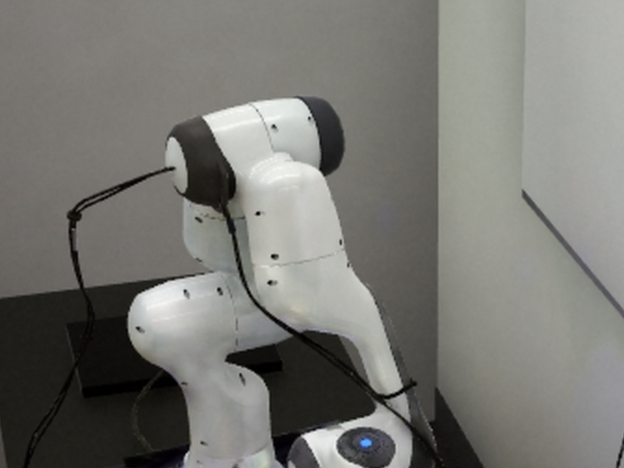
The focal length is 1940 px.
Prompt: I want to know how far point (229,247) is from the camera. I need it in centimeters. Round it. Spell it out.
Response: Two hundred forty-six centimetres.

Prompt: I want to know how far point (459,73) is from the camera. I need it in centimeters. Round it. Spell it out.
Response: Four hundred five centimetres.

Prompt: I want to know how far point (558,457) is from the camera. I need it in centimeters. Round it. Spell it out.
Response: Three hundred sixty-five centimetres.

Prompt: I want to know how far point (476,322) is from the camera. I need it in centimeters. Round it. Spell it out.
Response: Four hundred thirteen centimetres.

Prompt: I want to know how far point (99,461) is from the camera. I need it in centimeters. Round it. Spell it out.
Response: Three hundred five centimetres.

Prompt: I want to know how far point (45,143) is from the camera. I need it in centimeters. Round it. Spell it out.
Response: Four hundred nine centimetres.

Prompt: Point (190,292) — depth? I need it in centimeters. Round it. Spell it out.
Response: Two hundred fifty-four centimetres.

